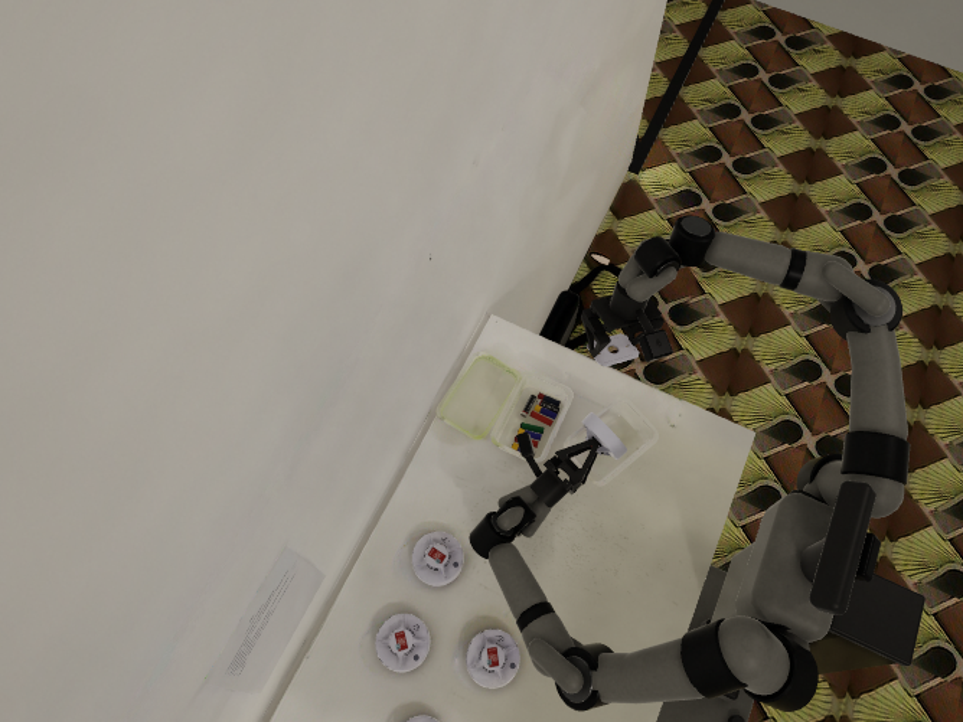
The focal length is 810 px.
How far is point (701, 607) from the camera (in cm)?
220.3
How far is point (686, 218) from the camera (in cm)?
125.4
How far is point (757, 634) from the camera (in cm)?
105.7
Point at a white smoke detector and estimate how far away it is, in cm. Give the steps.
Location: (499, 650)
Edge pixels: (472, 678), (513, 638)
Size in the image = sqrt((513 - 472)**2 + (678 - 638)**2) = 57 px
Actual size ~ 9.6 cm
Depth = focal length * actual size / size in the image = 810 * 9.6 / 57 = 136.4 cm
